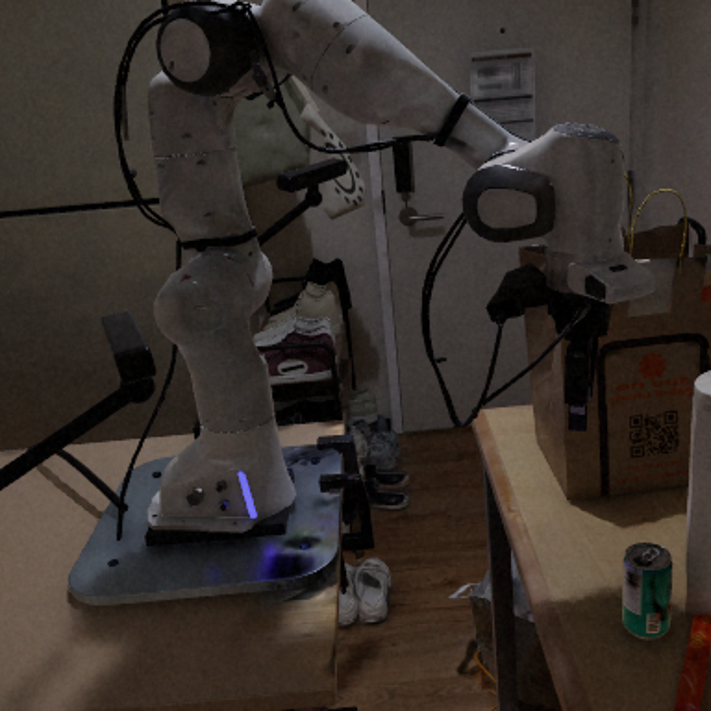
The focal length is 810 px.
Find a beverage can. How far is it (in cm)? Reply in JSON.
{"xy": [641, 565], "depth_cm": 97.6}
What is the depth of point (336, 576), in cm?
110.8
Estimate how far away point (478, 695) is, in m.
1.945
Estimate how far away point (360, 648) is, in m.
2.131
